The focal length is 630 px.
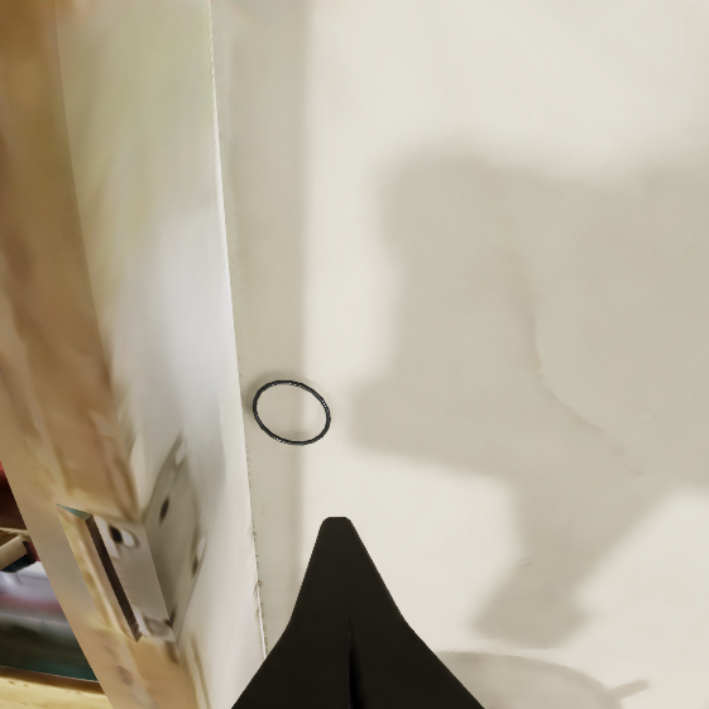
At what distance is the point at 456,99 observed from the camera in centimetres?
10.3

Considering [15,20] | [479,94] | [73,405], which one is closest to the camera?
[15,20]

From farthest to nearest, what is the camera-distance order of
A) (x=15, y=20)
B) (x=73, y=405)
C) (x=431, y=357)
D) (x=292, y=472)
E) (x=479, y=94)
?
1. (x=292, y=472)
2. (x=431, y=357)
3. (x=479, y=94)
4. (x=73, y=405)
5. (x=15, y=20)

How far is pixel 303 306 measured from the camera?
132 mm

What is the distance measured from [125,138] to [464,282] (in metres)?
0.07

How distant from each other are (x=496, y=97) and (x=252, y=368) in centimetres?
7.9

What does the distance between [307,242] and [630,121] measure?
0.07 metres

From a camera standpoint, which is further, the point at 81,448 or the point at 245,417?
the point at 245,417

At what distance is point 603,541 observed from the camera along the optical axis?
15.2 cm

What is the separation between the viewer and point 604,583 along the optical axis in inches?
6.32

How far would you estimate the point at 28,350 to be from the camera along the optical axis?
7.2cm

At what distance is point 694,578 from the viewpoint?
154mm

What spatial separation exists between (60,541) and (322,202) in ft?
0.26

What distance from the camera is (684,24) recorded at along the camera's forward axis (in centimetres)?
8.8

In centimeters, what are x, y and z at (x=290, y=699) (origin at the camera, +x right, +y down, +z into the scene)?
(-0.7, 3.7, 6.1)

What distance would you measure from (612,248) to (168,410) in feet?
0.28

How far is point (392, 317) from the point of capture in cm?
12.9

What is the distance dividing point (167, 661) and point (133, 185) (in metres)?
0.09

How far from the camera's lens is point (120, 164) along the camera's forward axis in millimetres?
72

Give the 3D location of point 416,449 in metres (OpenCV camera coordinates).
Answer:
(0.015, 0.022, 0.147)

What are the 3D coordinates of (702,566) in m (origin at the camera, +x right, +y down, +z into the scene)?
(0.099, 0.057, 0.151)

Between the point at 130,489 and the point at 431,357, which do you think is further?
the point at 431,357

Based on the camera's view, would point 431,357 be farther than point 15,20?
Yes
